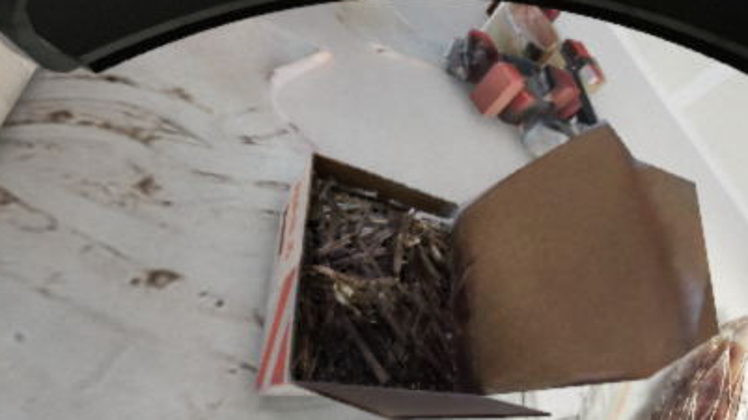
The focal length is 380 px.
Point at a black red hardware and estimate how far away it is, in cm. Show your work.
Position in the image: (478, 62)
Opposite edges: (449, 58), (558, 108)
Apparent size = √((558 − 449)² + (108 − 58)²) = 120 px
True size ≈ 11.1 cm
Distance = focal length × true size ÷ apparent size = 380 × 11.1 ÷ 120 = 35.1 cm
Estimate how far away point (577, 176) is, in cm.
17.6
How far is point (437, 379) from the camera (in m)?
0.176
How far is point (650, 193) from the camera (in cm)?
15.4
